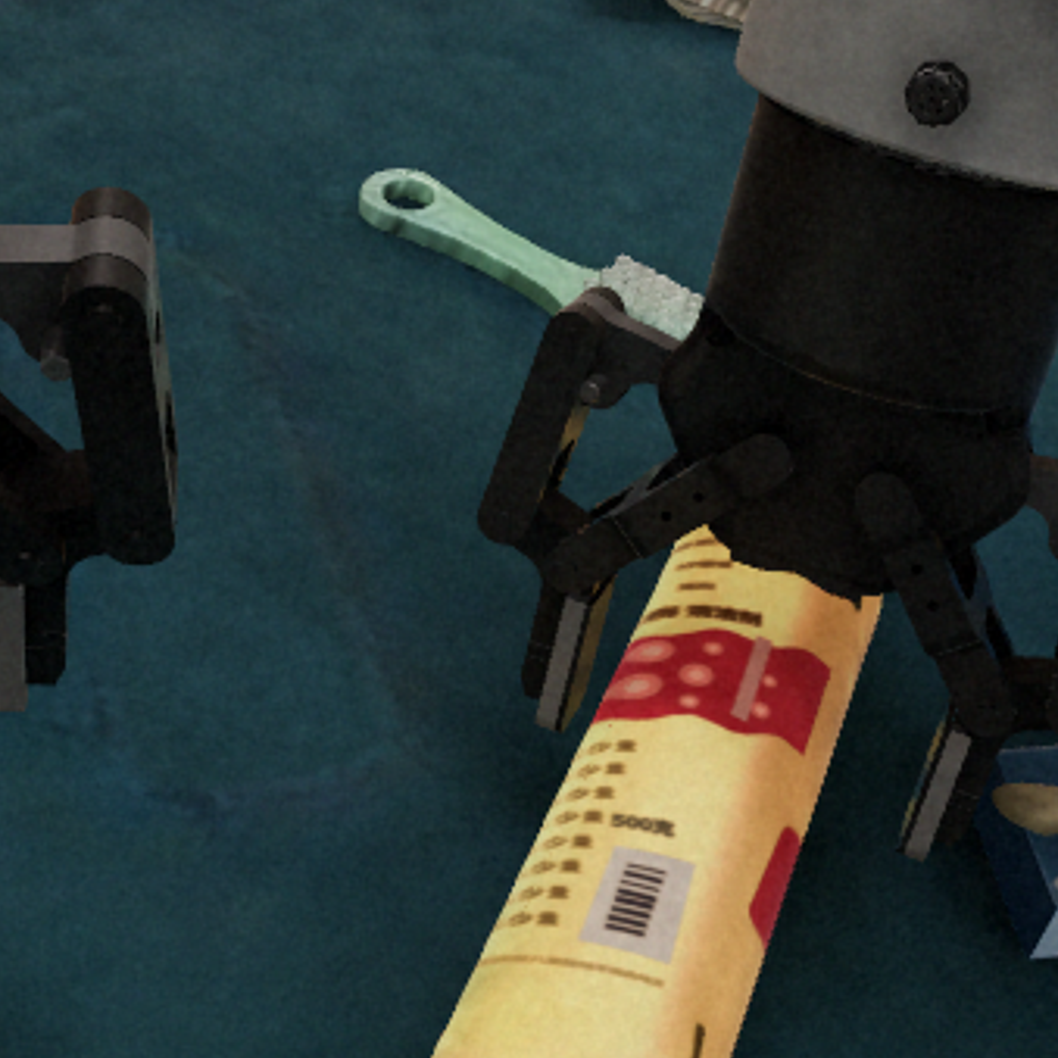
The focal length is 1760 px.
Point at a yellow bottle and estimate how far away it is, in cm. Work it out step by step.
Position in the image: (603, 950)
Edge pixels: (534, 843), (767, 939)
Apparent size = sqrt((767 - 534)^2 + (939 - 843)^2) = 252 px
Real size ≈ 5.5 cm
Depth = focal length * real size / apparent size = 1760 * 5.5 / 252 = 38.4 cm
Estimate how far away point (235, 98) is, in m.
0.65
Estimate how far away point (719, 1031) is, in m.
0.36
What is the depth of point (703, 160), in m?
0.67
